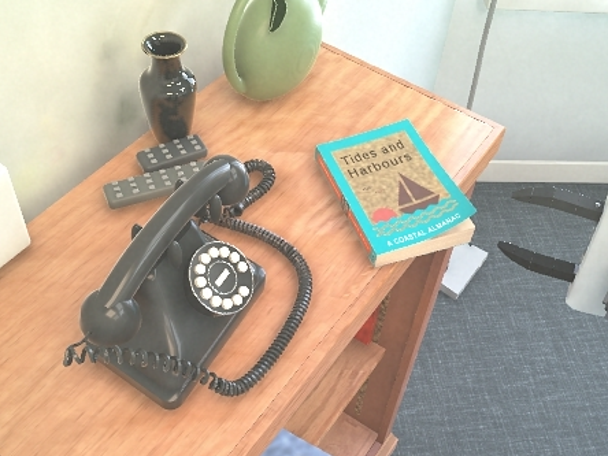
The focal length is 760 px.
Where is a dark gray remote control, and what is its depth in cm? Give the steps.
Location: (189, 144)
Endpoints: (139, 164), (203, 144)
Size in pixels = √((203 − 139)² + (164 − 144)²) = 67 px
True size ≈ 8.6 cm
Distance from the camera = focal length × true size / size in pixels = 760 × 8.6 / 67 = 97.6 cm
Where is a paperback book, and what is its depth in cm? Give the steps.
Location: (426, 210)
Endpoints: (348, 218), (442, 167)
Size in pixels = √((442 − 348)² + (218 − 167)²) = 107 px
True size ≈ 14.1 cm
Distance from the camera = focal length × true size / size in pixels = 760 × 14.1 / 107 = 100.1 cm
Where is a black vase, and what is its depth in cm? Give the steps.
Location: (173, 115)
Endpoints: (154, 33), (179, 138)
Size in pixels = √((179 − 154)² + (138 − 33)²) = 108 px
True size ≈ 13.6 cm
Distance from the camera = focal length × true size / size in pixels = 760 × 13.6 / 108 = 95.7 cm
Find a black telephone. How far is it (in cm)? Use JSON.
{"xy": [106, 323], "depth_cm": 69.1}
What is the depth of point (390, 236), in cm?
90.7
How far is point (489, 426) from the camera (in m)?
1.99
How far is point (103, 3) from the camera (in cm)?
90.5
